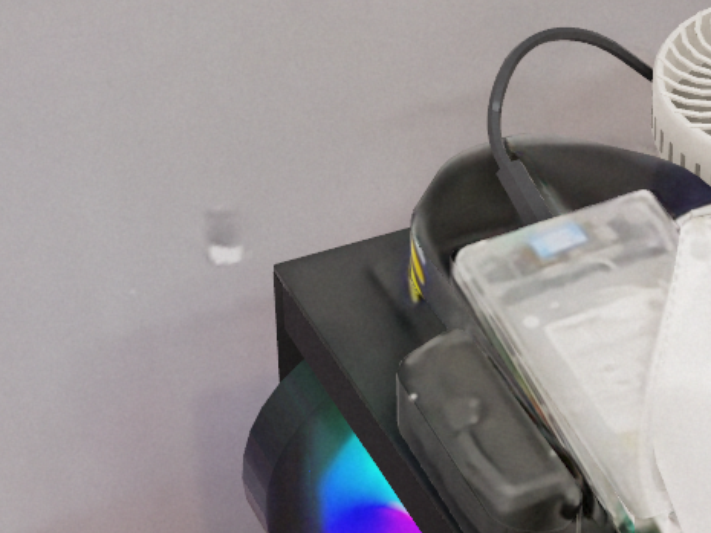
**Range to point <483, 379>?
a) 176.9 cm
b) 74.6 cm
c) 114.9 cm**
b) 74.6 cm

**Range to point <571, 300>?
a) 157.0 cm
b) 667.5 cm
c) 76.2 cm
d) 323.8 cm**
c) 76.2 cm

**Range to point <297, 495>?
a) 87.6 cm
b) 60.1 cm**
a) 87.6 cm

**Range to point <616, 468>?
a) 69.2 cm
b) 48.1 cm
c) 99.3 cm
d) 33.5 cm**
a) 69.2 cm

**Range to point <502, 252>?
a) 78.5 cm
b) 36.5 cm
c) 16.9 cm**
a) 78.5 cm

